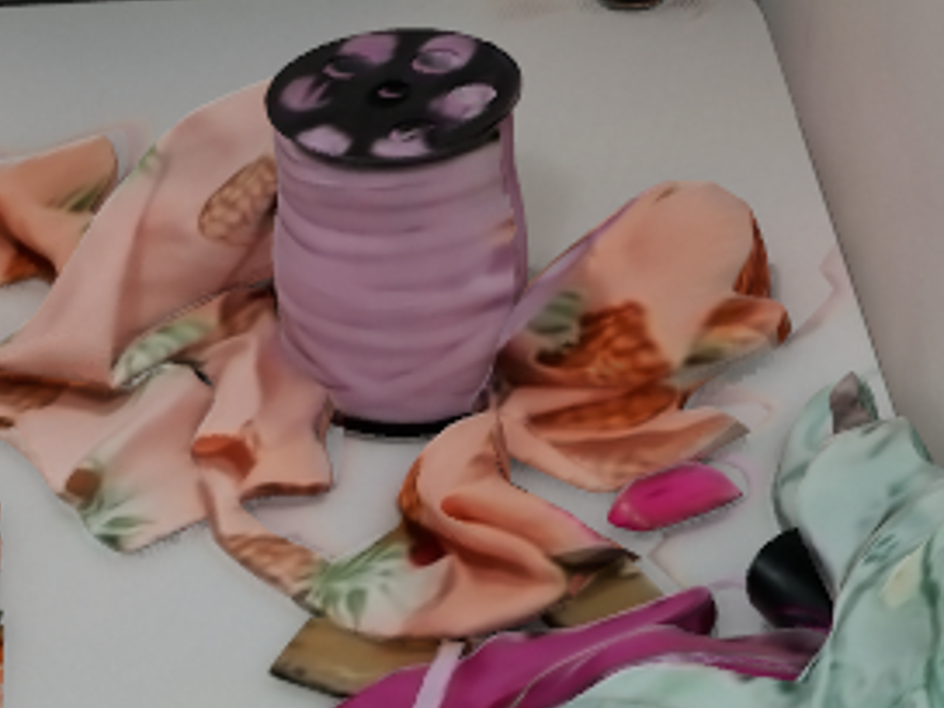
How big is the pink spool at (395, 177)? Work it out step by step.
Actual size ≈ 18.5 cm
Edges: (392, 28), (402, 437)
Apparent size = √((402 - 392)² + (437 - 28)²) = 409 px
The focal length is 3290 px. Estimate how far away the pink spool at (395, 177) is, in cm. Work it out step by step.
Distance from the camera = focal length × actual size / apparent size = 3290 × 18.5 / 409 = 148.8 cm
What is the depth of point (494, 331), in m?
1.505
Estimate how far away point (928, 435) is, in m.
1.489
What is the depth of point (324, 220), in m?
1.459
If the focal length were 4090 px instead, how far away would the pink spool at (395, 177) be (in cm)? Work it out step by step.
Distance from the camera = focal length × actual size / apparent size = 4090 × 18.5 / 409 = 185.0 cm
